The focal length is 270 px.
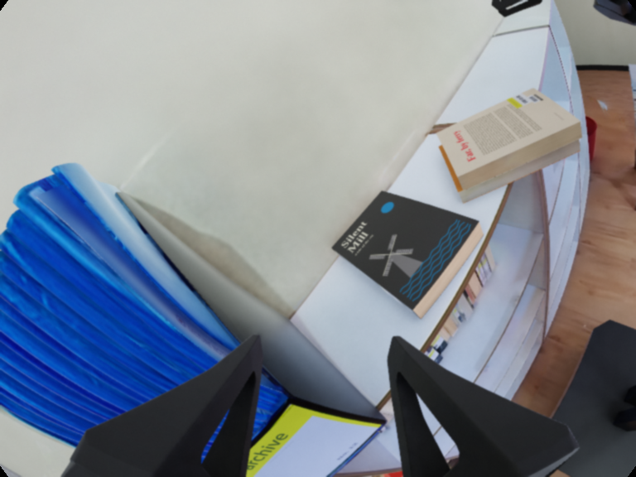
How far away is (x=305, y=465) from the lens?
191 mm

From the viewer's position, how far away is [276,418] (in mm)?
157

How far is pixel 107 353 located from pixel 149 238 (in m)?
0.12

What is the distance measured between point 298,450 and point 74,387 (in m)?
0.18

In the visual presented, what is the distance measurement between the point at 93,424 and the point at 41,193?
139mm

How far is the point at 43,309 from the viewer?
0.08 metres

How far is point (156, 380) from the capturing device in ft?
0.37

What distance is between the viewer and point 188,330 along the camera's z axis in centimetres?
13.4

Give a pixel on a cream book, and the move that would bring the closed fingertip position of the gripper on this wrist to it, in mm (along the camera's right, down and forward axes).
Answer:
(501,151), offset (240, -159, 186)

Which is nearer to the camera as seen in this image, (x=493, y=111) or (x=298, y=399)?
(x=298, y=399)

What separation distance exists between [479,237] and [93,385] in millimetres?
388

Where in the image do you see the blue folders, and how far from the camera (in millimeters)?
[71, 215], 90 millimeters

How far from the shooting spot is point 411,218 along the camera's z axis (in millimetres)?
372

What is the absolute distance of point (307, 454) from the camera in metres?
0.18

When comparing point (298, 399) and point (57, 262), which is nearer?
point (57, 262)

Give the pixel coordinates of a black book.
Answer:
(391, 241)

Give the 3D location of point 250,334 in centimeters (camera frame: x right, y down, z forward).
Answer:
(-5.5, 7.7, 20.4)

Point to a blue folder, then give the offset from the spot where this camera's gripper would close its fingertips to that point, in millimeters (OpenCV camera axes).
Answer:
(112, 302), offset (-102, -13, -2)

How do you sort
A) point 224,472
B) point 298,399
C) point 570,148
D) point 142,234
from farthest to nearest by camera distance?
1. point 570,148
2. point 142,234
3. point 298,399
4. point 224,472

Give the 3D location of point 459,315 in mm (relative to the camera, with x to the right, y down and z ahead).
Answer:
(299, 164, 502)

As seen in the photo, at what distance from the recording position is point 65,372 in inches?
3.26

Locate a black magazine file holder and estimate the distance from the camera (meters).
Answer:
(302, 436), 0.174 meters
